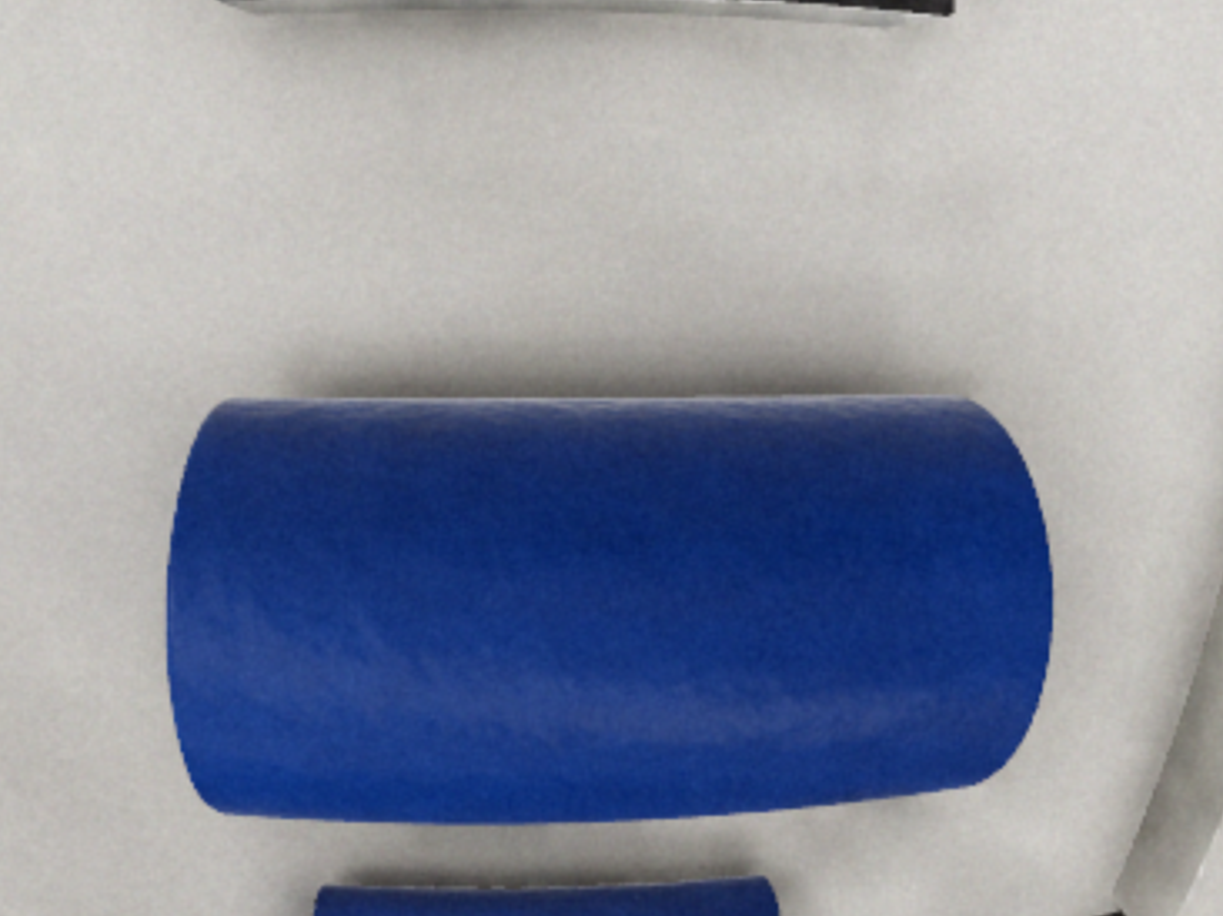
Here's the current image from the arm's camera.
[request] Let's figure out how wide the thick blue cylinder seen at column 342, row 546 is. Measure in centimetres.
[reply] 2.9
